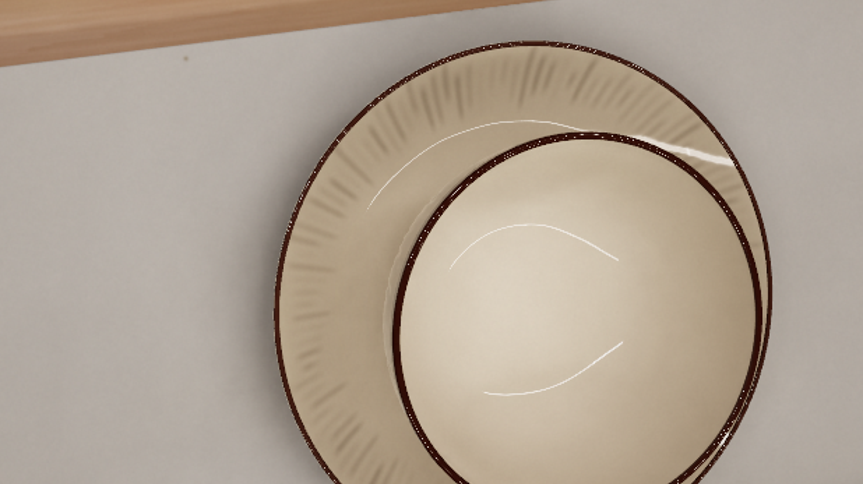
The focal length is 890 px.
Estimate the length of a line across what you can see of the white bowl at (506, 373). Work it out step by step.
Actual size ≈ 11.8 cm
Opposite edges: (403, 412), (746, 241)
Apparent size = √((746 - 403)² + (412 - 241)²) = 383 px
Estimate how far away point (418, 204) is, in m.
0.315
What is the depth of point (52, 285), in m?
0.298
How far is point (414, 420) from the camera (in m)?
0.253
